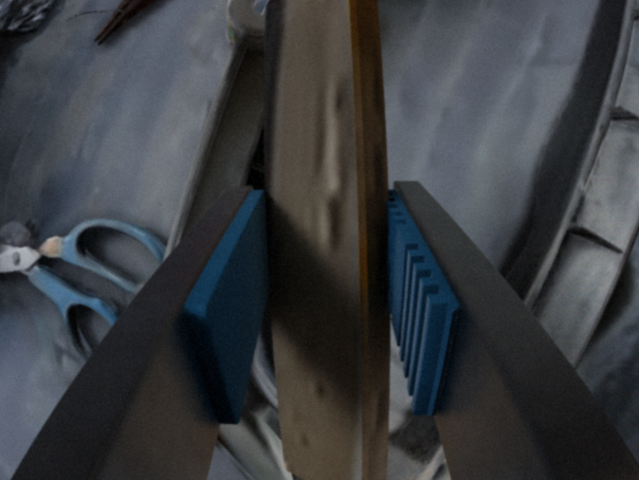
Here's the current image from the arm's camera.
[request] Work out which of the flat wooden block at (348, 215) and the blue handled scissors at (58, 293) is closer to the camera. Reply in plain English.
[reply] Of the flat wooden block at (348, 215) and the blue handled scissors at (58, 293), the camera is closer to the flat wooden block.
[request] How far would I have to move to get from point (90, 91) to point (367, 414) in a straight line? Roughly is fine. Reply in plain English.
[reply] In the real scene, point (90, 91) and point (367, 414) are separated by 26 centimetres, point to point.
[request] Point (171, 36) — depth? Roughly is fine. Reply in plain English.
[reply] Along the camera's viewing axis, point (171, 36) is 21 centimetres out.
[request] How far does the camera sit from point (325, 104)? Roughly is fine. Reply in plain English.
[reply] In camera coordinates, point (325, 104) has a depth of 7 centimetres.
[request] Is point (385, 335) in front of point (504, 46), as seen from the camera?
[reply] yes
